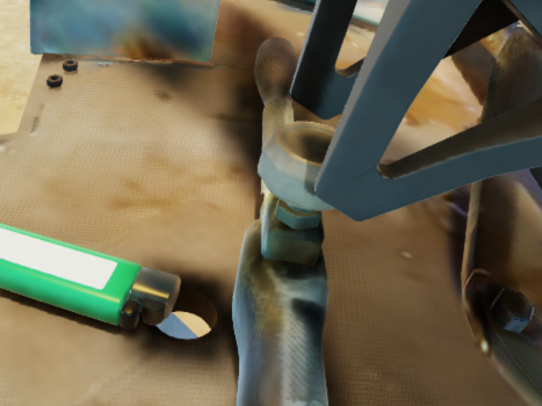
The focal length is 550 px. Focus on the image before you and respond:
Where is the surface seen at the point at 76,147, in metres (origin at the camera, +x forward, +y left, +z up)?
(0.233, 0.086, 0.026)

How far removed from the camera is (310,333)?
0.455ft

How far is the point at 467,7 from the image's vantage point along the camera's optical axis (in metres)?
0.084

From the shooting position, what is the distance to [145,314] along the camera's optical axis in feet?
0.525

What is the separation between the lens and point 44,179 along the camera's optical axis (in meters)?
0.213

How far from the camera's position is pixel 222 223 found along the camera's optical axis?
213 millimetres

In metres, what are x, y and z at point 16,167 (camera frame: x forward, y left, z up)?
(0.216, 0.107, 0.017)

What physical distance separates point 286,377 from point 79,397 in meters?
0.060

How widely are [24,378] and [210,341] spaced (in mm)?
58

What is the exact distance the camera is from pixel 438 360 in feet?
0.582

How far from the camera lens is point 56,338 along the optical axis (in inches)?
6.07

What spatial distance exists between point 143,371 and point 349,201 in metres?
0.079

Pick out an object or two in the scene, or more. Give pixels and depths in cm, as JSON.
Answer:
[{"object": "green lighter", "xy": [69, 270], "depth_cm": 16.1}]

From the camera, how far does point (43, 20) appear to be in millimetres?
279
